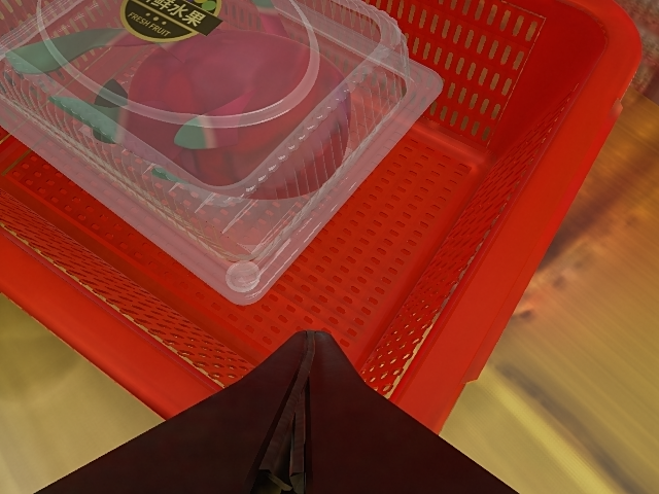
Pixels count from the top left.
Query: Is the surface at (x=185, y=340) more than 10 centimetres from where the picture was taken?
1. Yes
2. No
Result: 1
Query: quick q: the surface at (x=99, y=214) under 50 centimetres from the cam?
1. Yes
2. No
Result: 1
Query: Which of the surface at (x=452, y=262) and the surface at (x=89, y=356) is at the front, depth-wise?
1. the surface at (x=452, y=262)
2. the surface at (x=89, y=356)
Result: 2
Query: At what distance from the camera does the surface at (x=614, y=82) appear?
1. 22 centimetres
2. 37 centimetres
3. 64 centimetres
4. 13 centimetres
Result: 1
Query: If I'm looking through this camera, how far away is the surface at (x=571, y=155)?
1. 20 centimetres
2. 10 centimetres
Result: 1
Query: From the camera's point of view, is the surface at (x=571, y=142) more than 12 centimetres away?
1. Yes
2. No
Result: 1
